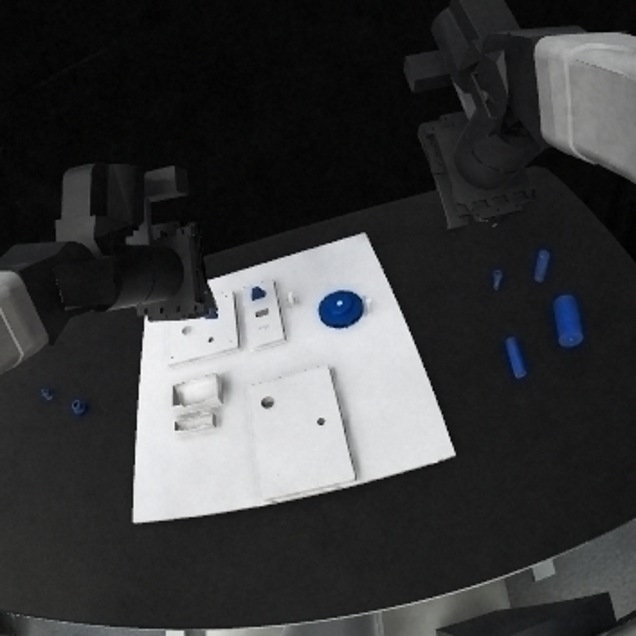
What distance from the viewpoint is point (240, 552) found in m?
0.43

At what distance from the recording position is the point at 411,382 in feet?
1.69

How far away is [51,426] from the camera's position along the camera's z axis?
57.7 centimetres

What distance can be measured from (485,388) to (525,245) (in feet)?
0.83

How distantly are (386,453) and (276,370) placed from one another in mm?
183

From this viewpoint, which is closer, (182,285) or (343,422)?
(182,285)

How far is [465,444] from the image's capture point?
1.510 ft

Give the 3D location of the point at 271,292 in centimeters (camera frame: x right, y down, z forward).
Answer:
(-6.9, -3.7, 64.3)

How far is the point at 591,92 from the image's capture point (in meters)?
0.14

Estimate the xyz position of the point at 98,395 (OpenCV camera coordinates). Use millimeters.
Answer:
(-331, 123, 600)

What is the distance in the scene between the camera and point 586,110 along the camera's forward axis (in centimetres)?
15.1

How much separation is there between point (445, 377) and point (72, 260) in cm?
42.6

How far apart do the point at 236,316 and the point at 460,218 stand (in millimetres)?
369

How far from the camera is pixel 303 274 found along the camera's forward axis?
0.67 metres

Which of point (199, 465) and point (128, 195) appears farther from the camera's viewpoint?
point (199, 465)

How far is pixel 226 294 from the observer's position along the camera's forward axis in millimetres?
659

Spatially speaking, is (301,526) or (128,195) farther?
(301,526)

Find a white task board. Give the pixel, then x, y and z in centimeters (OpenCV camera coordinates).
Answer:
(242,373), at (-10.0, 7.5, 57.2)
